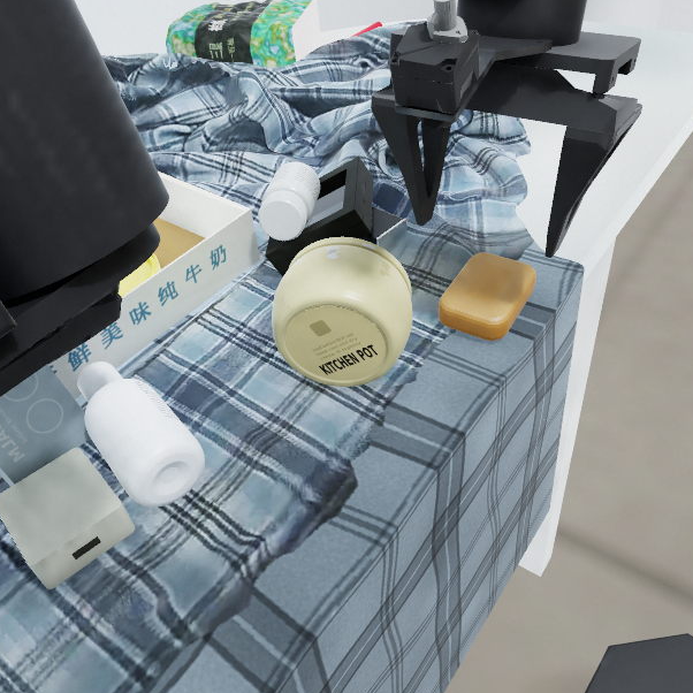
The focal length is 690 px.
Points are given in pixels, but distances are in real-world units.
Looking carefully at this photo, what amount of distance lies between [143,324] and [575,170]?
0.840 feet

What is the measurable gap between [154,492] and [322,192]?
0.251 m

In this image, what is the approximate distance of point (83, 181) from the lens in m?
0.137

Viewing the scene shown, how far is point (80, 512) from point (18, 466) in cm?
5.1

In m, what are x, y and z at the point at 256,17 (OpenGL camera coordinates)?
(-0.091, 0.332, -0.693)

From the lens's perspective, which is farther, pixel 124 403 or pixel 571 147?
pixel 124 403

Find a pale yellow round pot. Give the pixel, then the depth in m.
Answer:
[360,315], 0.337 m

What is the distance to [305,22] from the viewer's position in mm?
701

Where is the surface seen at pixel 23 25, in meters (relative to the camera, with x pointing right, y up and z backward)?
(-0.059, 0.059, -0.125)

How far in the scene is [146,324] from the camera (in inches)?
16.33

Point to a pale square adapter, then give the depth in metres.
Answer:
(67, 492), 0.319 metres

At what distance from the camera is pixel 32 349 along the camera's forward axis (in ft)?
0.854

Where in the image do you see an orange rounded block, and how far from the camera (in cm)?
(473, 310), 39.0 cm

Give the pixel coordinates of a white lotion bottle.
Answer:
(151, 469)

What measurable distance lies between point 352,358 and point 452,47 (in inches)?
6.51

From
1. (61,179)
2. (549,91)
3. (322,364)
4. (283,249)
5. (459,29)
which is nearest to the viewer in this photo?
(61,179)

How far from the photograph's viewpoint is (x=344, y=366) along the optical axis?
0.364m

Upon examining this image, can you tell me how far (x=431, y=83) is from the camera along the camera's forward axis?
0.244 meters

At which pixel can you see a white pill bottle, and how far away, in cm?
(302, 182), 44.6 cm

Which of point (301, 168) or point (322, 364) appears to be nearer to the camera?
point (322, 364)

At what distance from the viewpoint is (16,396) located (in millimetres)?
338

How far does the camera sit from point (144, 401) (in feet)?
1.101
